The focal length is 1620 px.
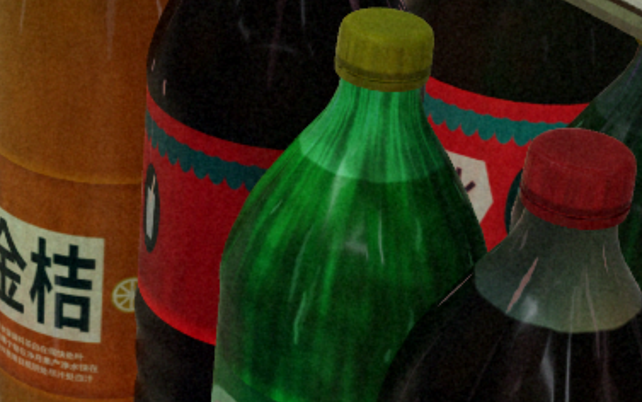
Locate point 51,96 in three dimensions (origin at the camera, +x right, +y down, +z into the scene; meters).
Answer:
(-0.108, -0.042, 0.648)

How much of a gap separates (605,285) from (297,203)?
109mm

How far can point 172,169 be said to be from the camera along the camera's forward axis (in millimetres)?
591

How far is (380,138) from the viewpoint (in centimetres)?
48.8

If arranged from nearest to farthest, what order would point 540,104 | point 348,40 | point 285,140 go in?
point 348,40, point 285,140, point 540,104

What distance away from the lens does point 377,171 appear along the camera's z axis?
48.7 cm

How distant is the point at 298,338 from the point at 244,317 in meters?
0.02

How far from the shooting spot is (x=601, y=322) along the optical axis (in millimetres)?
425

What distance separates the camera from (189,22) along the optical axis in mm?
574

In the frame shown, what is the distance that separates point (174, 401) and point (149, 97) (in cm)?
12.1

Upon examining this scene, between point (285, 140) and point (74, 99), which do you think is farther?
point (74, 99)

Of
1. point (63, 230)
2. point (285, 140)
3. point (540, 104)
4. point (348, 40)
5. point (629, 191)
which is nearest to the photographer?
point (629, 191)

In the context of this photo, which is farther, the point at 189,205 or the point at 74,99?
the point at 74,99

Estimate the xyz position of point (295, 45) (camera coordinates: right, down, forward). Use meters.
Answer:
(-0.009, -0.054, 0.559)

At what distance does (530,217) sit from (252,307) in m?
0.11

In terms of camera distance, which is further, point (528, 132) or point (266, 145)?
point (528, 132)

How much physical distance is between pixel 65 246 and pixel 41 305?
0.03 meters

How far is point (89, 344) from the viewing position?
2.299ft

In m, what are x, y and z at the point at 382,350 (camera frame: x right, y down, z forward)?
(0.019, 0.045, 0.490)

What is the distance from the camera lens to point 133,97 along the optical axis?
64.7cm

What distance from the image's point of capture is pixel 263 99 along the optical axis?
56.1 cm

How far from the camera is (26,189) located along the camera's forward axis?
26.53 inches

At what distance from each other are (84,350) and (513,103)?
21.9 cm
